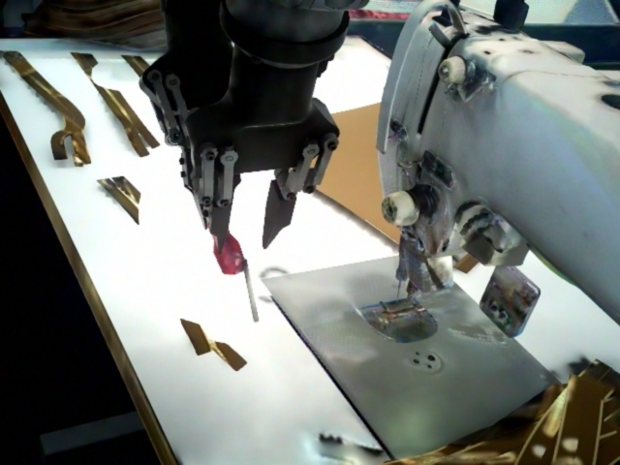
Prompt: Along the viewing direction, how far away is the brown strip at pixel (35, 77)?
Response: 0.909 m

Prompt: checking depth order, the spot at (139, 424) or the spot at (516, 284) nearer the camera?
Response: the spot at (516, 284)

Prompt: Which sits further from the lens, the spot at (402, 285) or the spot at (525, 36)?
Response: the spot at (402, 285)

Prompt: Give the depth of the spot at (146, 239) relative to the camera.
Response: 0.669 m

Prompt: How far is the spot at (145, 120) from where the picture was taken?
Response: 0.871 m

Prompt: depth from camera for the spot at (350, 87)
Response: 1.071 m

